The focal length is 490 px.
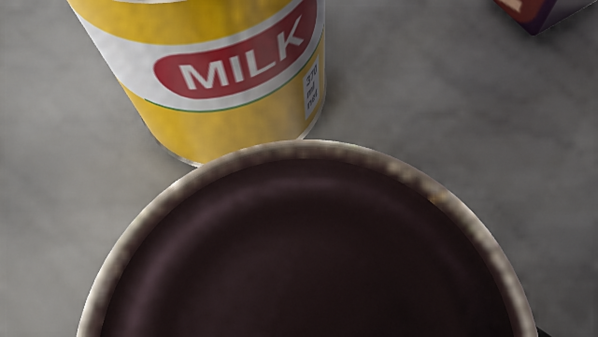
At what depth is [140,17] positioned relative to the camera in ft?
0.36

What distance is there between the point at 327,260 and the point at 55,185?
133 mm

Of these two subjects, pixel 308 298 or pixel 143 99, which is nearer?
pixel 308 298

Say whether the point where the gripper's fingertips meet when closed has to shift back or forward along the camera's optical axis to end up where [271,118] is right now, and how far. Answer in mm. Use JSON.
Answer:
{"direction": "forward", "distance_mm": 47}

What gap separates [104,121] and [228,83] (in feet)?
0.27

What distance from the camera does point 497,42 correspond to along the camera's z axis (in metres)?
0.20

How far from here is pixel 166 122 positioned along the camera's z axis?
6.13 inches

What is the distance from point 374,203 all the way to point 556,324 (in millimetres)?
99

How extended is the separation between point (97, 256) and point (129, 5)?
3.76 inches

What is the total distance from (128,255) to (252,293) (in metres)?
0.02

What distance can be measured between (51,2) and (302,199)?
18.7cm

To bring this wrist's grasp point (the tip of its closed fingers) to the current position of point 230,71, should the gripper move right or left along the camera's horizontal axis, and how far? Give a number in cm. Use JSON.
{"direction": "left", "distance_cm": 2.0}

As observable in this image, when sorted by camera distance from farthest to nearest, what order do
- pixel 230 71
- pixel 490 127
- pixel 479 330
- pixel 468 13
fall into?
pixel 468 13 → pixel 490 127 → pixel 230 71 → pixel 479 330

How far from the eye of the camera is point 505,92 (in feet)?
0.62

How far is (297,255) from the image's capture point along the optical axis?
0.09 metres

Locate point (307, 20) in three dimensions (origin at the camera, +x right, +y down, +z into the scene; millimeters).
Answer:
(2, -41, 135)

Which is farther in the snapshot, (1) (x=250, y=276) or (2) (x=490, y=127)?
(2) (x=490, y=127)

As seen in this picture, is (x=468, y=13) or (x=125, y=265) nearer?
(x=125, y=265)

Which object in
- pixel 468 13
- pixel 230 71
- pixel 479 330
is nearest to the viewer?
pixel 479 330

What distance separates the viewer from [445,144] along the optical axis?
18.0 centimetres

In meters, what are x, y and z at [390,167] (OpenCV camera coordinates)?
(0.017, 0.000, 0.093)

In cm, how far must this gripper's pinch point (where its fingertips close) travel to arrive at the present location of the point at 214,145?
7.4

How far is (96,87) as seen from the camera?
19.8cm

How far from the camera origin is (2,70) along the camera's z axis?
0.670ft

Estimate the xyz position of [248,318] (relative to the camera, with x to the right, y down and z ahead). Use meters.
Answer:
(-0.009, 0.025, 0.083)

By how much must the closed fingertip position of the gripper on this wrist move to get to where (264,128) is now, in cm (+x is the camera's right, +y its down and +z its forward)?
(-1.3, -4.8, 5.0)

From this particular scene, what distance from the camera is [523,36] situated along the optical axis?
0.20 m
